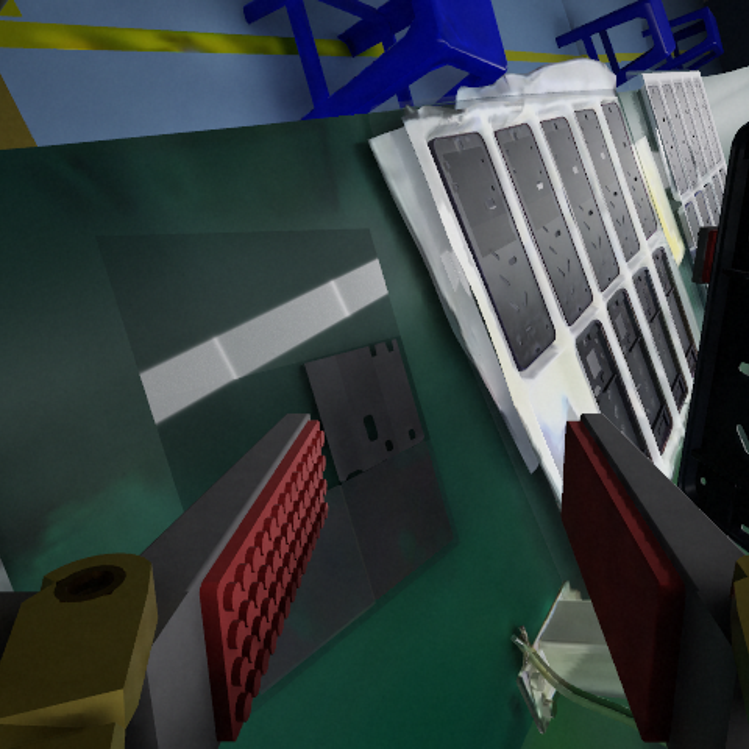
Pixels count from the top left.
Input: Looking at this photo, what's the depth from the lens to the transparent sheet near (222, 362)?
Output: ~25.8 centimetres
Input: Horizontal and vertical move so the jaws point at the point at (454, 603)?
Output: 0.5 centimetres right, 16.6 centimetres down
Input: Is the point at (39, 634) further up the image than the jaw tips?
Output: No
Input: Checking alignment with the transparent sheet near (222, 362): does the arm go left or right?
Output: Left
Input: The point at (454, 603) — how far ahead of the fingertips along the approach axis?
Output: ~19.2 centimetres
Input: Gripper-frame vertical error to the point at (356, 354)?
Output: 2.3 centimetres down
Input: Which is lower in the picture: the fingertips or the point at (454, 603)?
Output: The point at (454, 603)
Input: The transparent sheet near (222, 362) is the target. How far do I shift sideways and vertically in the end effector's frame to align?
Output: 9.3 centimetres left, 1.1 centimetres down
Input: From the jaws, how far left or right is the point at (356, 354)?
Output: 4.7 centimetres left
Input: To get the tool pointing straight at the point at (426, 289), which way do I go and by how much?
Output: 1.3 centimetres left, 0.1 centimetres up
